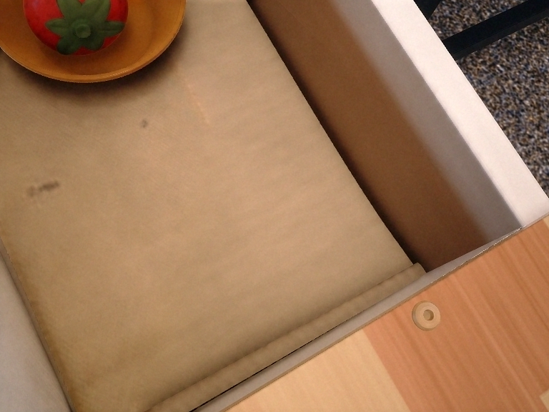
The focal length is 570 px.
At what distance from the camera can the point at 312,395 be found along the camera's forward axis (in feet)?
0.428

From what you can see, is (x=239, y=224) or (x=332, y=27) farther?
(x=239, y=224)

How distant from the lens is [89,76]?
8.68 inches

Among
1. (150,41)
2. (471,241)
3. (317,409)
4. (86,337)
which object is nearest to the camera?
(317,409)

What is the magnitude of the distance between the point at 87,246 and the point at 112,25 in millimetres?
90

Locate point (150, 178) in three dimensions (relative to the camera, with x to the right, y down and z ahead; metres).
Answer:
(-0.053, -0.012, 0.241)

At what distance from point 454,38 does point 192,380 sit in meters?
0.534

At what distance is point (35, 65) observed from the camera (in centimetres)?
21.9

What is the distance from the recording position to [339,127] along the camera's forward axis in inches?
9.67

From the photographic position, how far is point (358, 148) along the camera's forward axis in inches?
9.37

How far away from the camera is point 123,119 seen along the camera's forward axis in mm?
246

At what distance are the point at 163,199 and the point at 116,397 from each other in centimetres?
8.1

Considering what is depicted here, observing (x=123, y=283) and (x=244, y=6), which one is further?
(x=244, y=6)

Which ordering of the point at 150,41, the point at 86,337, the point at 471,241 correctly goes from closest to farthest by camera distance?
the point at 471,241
the point at 86,337
the point at 150,41

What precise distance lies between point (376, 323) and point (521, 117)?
0.754 meters

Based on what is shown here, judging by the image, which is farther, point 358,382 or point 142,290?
point 142,290

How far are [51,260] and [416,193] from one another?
0.482 feet

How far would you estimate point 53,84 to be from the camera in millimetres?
247

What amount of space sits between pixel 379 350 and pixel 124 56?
0.584ft

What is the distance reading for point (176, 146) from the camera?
9.66 inches

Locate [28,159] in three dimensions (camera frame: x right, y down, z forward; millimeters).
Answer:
(-103, -19, 237)

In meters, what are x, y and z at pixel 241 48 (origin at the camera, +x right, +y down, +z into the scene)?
(-0.015, -0.073, 0.261)

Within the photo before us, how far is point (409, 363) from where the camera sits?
5.36 inches
